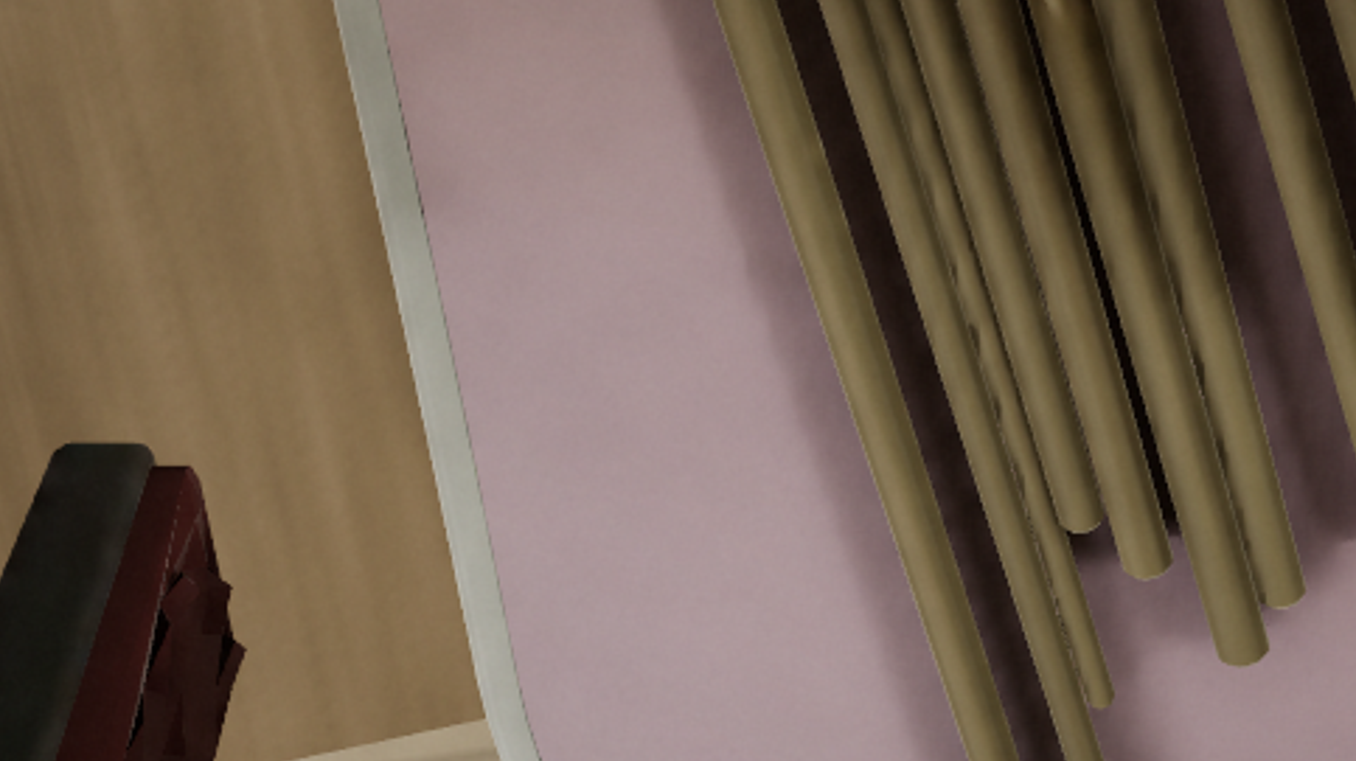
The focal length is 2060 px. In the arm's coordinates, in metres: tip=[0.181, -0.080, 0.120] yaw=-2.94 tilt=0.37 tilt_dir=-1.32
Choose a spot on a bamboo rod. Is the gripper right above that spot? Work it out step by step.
Bamboo rod: pixel (874, 411)
Going straight down, the gripper lands at: (880, 225)
Error right in the image ~ 0.000 m
Error up in the image ~ -0.015 m
Image right, in the arm's axes = (cos(yaw), sin(yaw)) = (cos(-2.94), sin(-2.94)) = (-0.980, -0.200)
Image up, in the arm's axes = (-sin(yaw), cos(yaw)) = (0.200, -0.980)
Move = error right * image right + error up * image up = 0.000 * (-0.980, -0.200) + (-0.015) * (0.200, -0.980) = (-0.003, 0.015) m
New position = tip + move = (0.181, -0.080) + (-0.003, 0.015) = (0.178, -0.065) m
Length of the move = sqrt((-0.003)**2 + 0.015**2) = 0.015 m
Lined up (within 0.02 m)? 0.015 < 0.02, so yes
